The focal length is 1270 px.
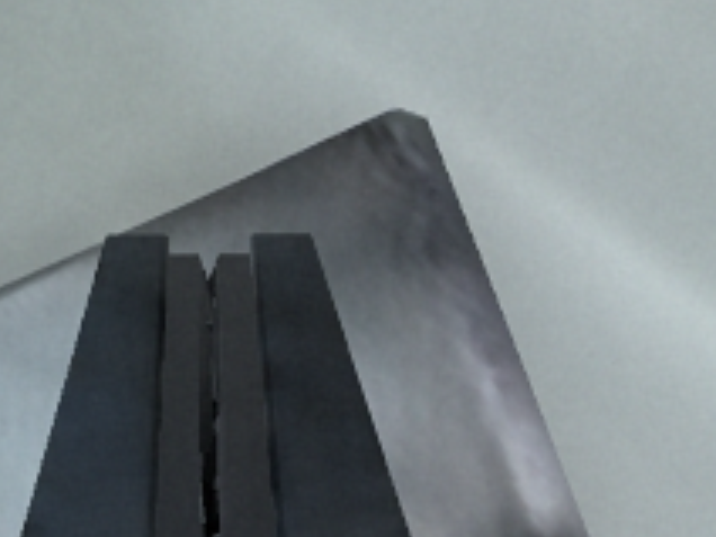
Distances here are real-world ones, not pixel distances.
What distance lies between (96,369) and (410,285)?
126 millimetres

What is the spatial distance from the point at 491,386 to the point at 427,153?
0.037 metres

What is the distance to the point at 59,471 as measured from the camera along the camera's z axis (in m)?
0.056

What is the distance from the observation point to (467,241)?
0.633 feet

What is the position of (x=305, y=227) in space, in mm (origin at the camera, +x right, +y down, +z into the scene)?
(-8, -6, 192)

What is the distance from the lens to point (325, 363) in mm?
66

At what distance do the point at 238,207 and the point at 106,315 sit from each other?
0.124 meters

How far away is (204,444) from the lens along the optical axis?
0.206ft

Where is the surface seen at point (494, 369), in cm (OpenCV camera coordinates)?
(1.9, 1.4, 18.5)

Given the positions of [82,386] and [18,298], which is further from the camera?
[18,298]

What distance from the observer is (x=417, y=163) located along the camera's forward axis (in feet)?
0.638

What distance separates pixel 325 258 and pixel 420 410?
26 millimetres

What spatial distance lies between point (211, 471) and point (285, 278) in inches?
0.63

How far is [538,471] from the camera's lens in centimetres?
18.1

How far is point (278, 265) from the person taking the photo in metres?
0.077

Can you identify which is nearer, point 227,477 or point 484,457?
point 227,477

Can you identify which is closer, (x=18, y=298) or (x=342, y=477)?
(x=342, y=477)

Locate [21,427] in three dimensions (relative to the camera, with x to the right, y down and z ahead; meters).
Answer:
(-0.050, 0.024, 0.185)

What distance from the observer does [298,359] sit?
0.218ft

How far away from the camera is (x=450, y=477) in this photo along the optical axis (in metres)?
0.181

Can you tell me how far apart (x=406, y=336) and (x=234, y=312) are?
11.5 centimetres
